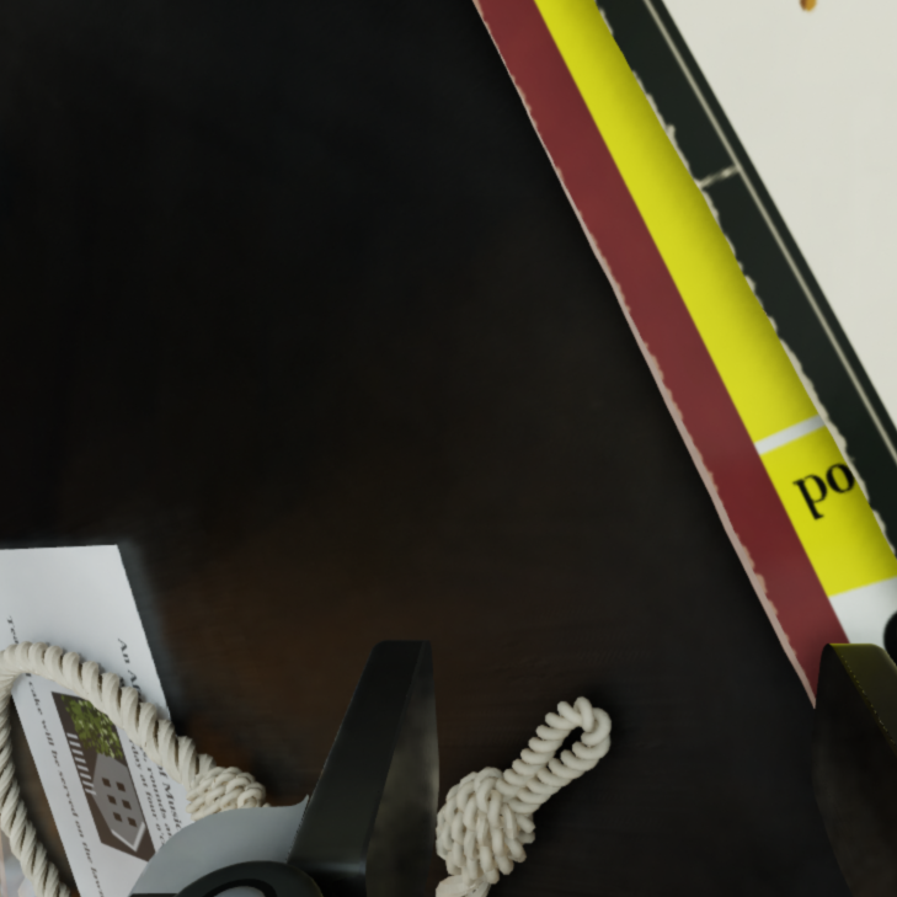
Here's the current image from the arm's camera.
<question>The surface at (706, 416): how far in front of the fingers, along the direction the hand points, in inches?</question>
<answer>Approximately 0.9 inches.</answer>
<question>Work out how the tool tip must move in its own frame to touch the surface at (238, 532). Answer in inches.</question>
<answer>Left 3.7 inches, down 0.9 inches, forward 4.5 inches.</answer>
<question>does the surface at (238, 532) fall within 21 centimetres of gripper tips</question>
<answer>Yep.</answer>
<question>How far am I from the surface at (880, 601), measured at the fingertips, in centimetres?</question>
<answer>Approximately 3.6 centimetres.</answer>
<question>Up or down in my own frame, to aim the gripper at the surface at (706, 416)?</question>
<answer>Up.</answer>
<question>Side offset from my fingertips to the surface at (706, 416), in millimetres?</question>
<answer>Right 12 millimetres.</answer>
